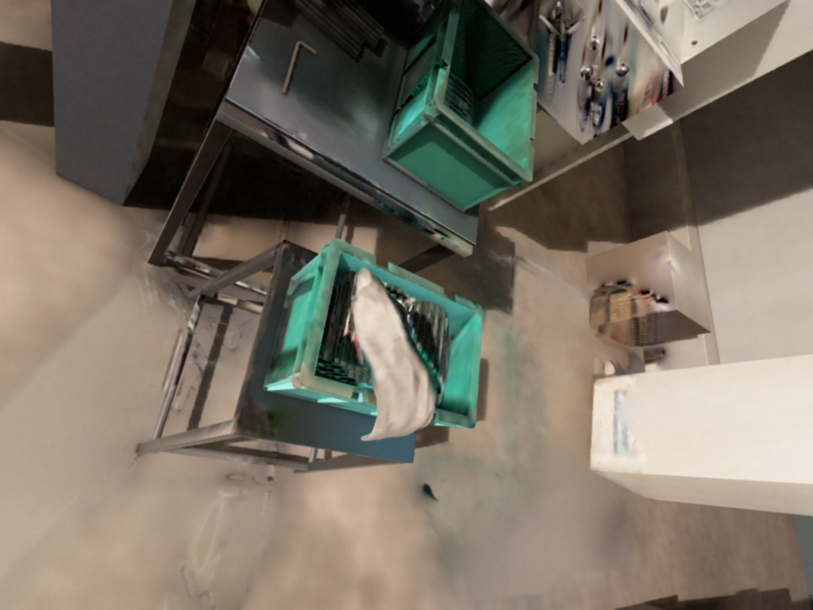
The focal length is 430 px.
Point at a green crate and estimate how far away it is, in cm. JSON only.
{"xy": [495, 79], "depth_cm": 83.3}
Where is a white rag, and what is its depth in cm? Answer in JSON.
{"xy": [399, 384], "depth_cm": 56.9}
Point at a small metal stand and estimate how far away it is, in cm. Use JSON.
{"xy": [268, 420], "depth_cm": 62.4}
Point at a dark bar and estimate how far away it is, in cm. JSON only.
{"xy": [332, 34], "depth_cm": 68.1}
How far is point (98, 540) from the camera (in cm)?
90.3
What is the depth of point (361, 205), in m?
1.545
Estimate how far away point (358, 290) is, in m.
0.602
